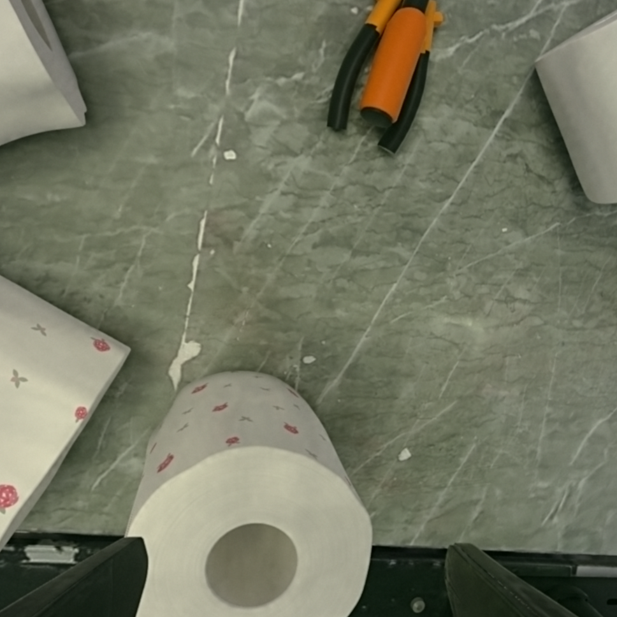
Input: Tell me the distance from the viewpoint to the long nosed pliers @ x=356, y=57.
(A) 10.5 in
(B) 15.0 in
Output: A
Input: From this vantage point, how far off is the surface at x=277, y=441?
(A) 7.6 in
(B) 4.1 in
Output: A
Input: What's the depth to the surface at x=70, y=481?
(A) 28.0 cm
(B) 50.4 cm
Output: A
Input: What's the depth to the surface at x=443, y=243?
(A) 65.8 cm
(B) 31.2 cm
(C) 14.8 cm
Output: B
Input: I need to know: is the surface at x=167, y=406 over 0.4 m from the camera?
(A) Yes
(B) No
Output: B
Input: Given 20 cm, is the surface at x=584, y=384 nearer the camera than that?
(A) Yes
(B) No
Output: B
